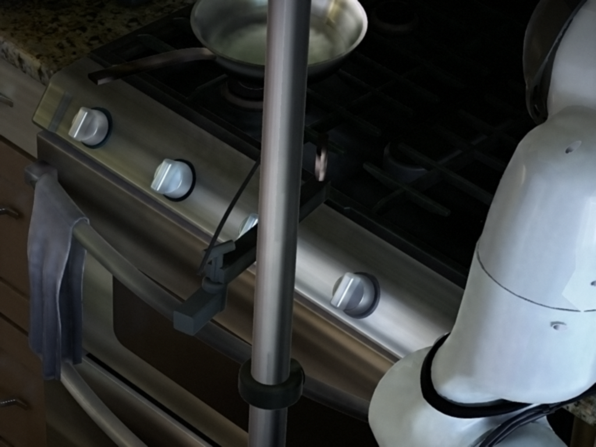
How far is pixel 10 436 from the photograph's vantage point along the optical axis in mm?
3149

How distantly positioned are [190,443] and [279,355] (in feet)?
2.933

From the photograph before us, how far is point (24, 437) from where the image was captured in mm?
3119

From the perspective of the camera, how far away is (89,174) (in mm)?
2559

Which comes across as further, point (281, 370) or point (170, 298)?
point (170, 298)

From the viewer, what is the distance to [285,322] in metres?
1.757

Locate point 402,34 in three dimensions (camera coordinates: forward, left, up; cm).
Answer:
(274.7, -13.2, 23.9)

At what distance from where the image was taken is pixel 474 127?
251.8cm

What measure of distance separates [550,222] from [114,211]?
3.921 feet

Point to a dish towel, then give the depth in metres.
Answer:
(53, 337), 2.649 metres

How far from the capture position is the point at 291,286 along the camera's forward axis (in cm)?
173.9

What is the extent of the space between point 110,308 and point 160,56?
0.344m

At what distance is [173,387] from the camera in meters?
2.622

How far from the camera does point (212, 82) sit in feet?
8.375

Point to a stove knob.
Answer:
(358, 288)

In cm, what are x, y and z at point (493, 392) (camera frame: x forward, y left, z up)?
(150.3, -13.5, -11.7)

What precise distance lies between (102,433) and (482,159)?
66.1 cm

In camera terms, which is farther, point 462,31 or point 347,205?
point 462,31

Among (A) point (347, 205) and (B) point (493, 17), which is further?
(B) point (493, 17)
